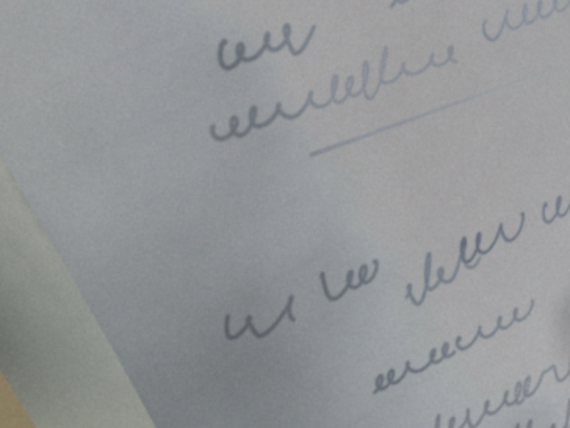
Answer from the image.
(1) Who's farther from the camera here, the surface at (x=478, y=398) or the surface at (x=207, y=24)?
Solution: the surface at (x=478, y=398)
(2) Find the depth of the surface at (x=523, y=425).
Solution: 0.15 m
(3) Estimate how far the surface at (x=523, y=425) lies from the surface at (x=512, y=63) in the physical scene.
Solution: 0.05 m
